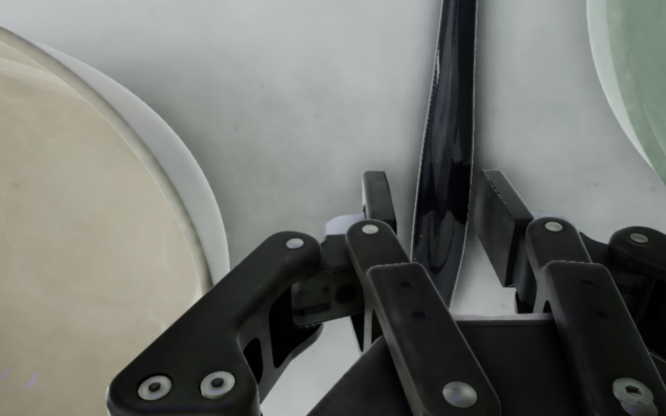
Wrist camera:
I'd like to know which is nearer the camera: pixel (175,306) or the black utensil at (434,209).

The black utensil at (434,209)

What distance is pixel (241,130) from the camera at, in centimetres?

18.6 centimetres

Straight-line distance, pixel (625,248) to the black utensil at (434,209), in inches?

2.5 inches

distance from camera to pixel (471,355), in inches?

3.2 inches

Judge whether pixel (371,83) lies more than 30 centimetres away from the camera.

No

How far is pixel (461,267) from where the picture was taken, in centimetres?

19.0 centimetres

